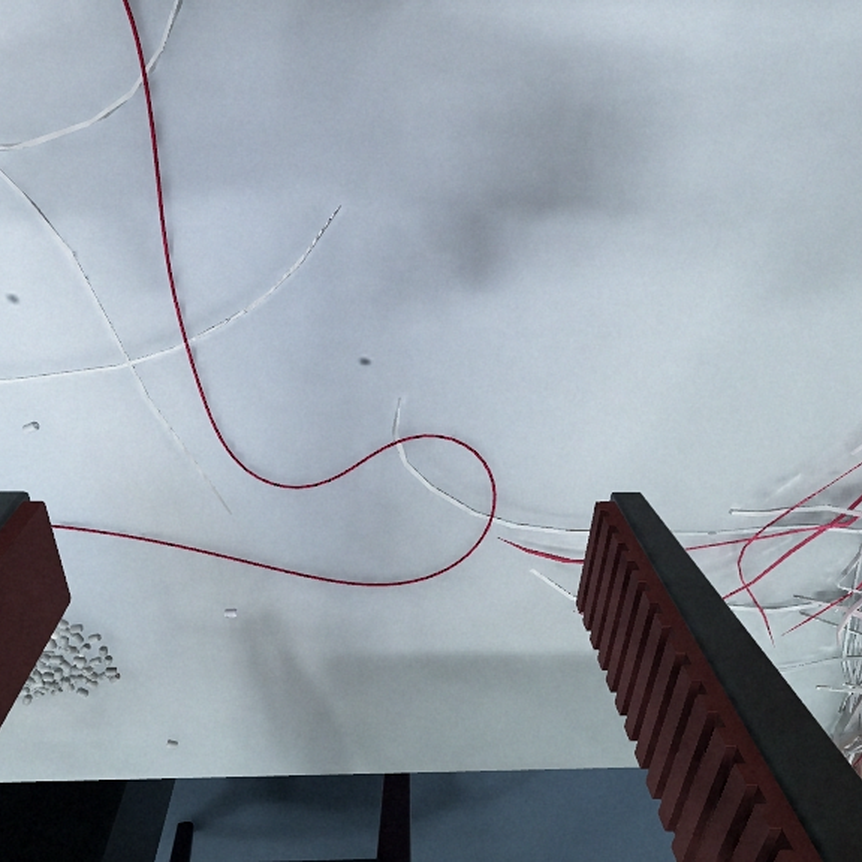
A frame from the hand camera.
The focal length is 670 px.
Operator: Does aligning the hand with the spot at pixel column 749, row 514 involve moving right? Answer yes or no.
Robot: yes
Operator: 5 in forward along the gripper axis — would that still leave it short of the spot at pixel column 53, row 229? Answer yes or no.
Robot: no
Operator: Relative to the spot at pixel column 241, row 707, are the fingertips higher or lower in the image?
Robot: higher
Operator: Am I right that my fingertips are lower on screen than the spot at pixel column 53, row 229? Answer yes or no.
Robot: yes
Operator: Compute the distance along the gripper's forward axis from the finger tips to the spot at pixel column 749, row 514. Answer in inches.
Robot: 3.1
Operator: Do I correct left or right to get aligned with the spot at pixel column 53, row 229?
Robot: left
